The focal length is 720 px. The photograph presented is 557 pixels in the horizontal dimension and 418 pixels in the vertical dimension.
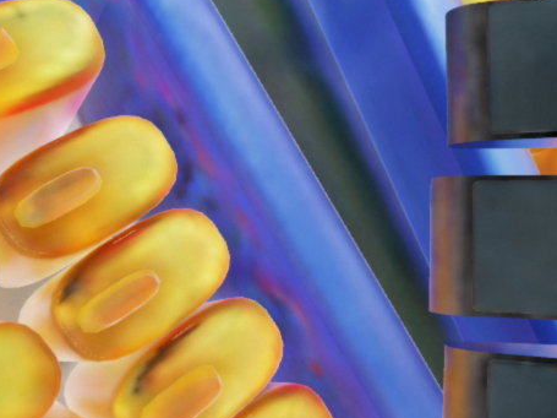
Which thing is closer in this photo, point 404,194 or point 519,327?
point 519,327

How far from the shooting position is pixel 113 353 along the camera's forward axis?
0.495ft

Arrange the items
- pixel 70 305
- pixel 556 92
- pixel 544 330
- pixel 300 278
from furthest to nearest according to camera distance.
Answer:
pixel 544 330 → pixel 300 278 → pixel 70 305 → pixel 556 92

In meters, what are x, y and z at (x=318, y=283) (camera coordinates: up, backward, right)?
(-0.018, -0.169, 0.010)

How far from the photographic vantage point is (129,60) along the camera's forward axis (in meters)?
0.178

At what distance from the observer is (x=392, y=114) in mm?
257

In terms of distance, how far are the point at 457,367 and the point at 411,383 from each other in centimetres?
5.2

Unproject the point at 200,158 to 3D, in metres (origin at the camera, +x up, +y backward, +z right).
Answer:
(0.012, -0.176, -0.019)

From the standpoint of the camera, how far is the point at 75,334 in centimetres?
14.8

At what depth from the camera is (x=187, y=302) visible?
159mm

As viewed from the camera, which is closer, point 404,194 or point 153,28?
point 153,28

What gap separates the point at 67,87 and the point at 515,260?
0.329 ft

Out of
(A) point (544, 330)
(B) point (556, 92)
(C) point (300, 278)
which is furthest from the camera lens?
(A) point (544, 330)

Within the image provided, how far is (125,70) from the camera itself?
0.181 meters

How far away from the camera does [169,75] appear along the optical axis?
0.168 m

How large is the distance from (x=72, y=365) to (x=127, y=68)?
9.2cm

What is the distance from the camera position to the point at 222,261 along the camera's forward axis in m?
0.165

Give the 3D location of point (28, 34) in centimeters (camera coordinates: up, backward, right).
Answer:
(3.7, -15.4, -5.3)

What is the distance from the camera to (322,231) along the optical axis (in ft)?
0.561

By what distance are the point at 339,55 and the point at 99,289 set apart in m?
0.155

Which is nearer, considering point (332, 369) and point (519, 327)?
point (332, 369)
